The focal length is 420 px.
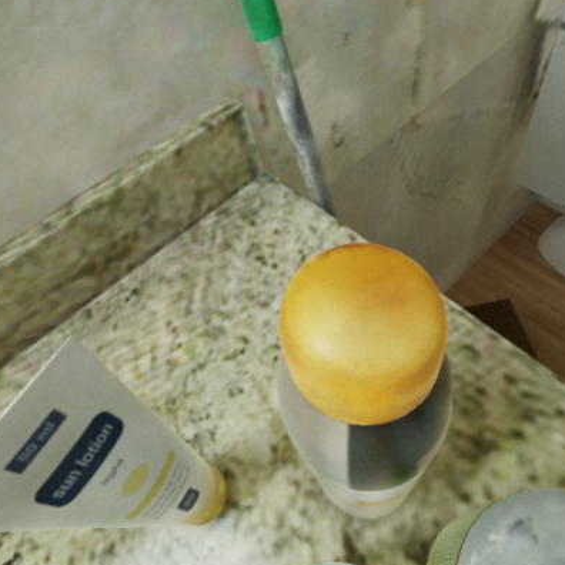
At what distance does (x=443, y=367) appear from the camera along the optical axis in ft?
0.332

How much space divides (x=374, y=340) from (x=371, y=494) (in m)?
0.081

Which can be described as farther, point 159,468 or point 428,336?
point 159,468

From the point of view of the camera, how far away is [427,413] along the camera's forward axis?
0.099 meters

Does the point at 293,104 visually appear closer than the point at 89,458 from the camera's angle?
No

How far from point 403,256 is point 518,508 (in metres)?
0.091

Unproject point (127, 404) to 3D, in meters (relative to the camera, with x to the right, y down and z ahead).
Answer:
(-0.057, 0.044, 0.159)

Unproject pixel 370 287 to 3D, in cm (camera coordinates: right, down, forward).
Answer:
(1.7, 0.1, 8.4)

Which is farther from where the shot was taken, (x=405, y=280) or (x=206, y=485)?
(x=206, y=485)

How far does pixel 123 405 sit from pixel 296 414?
7.9 centimetres

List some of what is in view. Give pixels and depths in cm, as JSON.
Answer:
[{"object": "white tube", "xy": [47, 467], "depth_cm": 13.7}, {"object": "toiletry container", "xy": [375, 478], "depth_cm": 11.4}]

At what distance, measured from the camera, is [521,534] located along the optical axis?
0.388 feet

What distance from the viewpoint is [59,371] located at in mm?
130

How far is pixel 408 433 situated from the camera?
0.324 ft

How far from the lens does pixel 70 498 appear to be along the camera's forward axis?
149 millimetres

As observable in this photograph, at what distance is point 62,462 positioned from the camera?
14.1cm

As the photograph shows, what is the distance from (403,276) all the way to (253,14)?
0.229 m

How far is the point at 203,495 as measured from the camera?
219 millimetres
